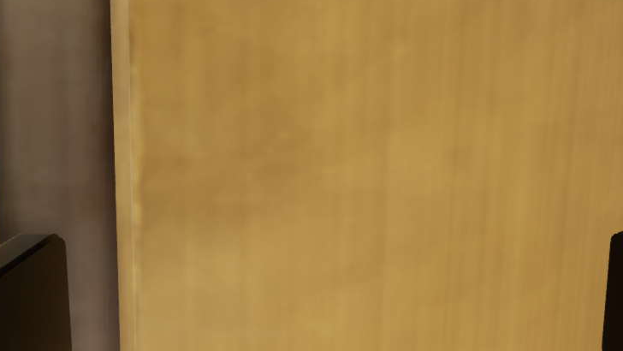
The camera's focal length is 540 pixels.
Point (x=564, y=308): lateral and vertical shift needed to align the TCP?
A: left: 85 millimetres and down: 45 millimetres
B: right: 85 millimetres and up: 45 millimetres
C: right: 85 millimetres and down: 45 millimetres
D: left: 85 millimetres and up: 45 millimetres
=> C
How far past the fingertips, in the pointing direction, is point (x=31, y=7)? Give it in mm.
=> 20 millimetres
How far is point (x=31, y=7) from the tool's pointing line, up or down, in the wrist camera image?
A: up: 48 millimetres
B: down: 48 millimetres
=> A
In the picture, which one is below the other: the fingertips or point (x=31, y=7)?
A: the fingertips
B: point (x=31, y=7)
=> A
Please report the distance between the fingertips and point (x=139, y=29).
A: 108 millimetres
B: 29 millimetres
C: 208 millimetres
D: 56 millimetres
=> D
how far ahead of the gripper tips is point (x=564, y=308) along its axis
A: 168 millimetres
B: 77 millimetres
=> B
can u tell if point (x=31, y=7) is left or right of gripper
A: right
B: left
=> B
